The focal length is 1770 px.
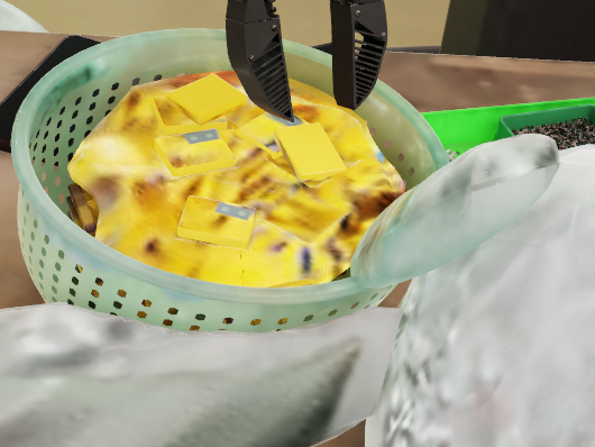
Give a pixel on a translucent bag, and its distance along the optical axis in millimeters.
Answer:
(390, 246), 906 millimeters

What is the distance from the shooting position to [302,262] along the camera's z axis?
3.212ft

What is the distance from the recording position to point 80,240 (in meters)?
0.95

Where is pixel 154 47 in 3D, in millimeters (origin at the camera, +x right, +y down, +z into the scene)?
(-90, -110, 1110)

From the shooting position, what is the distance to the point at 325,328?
0.96 meters

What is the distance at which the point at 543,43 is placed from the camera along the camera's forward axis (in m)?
1.81

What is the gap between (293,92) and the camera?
1114 mm

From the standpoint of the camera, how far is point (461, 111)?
1.23m

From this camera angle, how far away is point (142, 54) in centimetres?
110.7

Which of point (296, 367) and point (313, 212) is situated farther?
point (313, 212)

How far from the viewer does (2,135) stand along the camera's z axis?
3.878ft

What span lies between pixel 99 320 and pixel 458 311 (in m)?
0.20

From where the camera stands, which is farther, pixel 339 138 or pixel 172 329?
pixel 339 138

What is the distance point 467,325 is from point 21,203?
0.27m

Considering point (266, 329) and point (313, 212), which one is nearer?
point (266, 329)

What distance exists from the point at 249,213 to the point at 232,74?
0.15 meters

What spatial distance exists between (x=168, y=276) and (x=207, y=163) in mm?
117

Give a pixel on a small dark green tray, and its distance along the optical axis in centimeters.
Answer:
(523,119), 123.2 centimeters

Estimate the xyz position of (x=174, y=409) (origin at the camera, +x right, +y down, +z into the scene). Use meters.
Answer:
(-0.062, 0.094, 0.895)
